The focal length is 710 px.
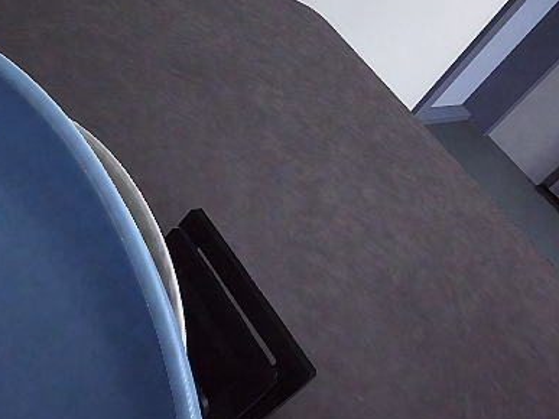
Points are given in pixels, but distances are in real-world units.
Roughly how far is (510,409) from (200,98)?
0.385 meters

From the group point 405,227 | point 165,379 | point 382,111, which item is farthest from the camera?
point 382,111

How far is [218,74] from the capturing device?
0.722 metres

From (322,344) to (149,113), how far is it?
245 mm

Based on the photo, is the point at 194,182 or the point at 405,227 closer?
the point at 194,182

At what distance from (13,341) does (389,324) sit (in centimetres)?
49.0

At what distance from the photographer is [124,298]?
11.9 centimetres

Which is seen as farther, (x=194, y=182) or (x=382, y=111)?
(x=382, y=111)

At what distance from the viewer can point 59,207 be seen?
0.424 ft

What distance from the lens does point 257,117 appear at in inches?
27.78

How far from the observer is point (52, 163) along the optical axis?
0.127 metres

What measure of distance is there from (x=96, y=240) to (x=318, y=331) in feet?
1.400

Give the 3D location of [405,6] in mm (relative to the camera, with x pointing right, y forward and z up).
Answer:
(204, 1212, 333)

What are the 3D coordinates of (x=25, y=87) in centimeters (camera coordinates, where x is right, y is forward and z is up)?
(-3.9, 10.8, 1.9)

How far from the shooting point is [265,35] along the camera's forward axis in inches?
33.33

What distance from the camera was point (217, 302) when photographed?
0.391m

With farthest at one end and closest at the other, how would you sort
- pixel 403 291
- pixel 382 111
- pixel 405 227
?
pixel 382 111 → pixel 405 227 → pixel 403 291

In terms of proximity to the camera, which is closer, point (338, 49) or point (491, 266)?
point (491, 266)

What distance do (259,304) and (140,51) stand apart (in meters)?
0.358

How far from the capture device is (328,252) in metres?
0.616

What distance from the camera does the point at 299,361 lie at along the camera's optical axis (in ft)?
1.265

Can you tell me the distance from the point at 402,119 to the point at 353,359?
17.15 inches

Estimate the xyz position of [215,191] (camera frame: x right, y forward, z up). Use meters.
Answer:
(-0.053, 0.585, 0.015)
